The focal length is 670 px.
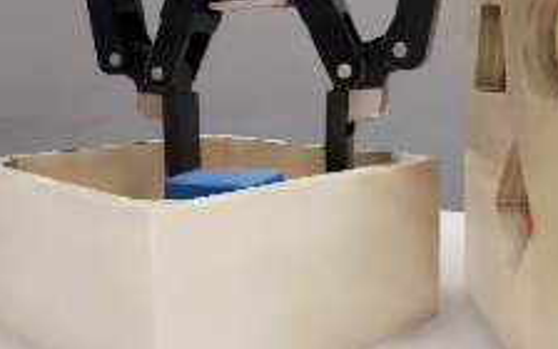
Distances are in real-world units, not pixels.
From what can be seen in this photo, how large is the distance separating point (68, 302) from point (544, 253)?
0.138 m

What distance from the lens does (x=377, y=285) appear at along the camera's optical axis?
0.237m

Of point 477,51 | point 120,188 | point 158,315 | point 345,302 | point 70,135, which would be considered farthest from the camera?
point 70,135

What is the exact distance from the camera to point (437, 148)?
150.8 cm

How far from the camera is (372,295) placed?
0.235 meters

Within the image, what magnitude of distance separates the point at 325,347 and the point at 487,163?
3.58 inches

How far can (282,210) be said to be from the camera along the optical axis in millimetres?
198

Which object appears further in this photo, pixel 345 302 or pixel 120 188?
pixel 120 188

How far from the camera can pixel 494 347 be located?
24.3 centimetres

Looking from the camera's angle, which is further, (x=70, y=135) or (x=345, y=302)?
(x=70, y=135)

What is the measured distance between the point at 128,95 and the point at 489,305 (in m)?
1.658

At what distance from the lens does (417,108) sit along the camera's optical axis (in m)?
1.510

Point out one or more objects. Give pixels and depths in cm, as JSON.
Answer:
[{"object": "wooden open box", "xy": [215, 267], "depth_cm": 18.2}]

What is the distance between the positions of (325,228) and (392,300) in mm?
48

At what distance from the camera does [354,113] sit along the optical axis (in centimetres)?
23.4

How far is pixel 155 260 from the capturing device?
0.168 metres

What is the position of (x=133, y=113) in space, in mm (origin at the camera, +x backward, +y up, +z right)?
(-1818, 171, -408)

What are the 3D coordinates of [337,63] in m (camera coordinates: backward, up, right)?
(-0.227, 0.038, 0.019)
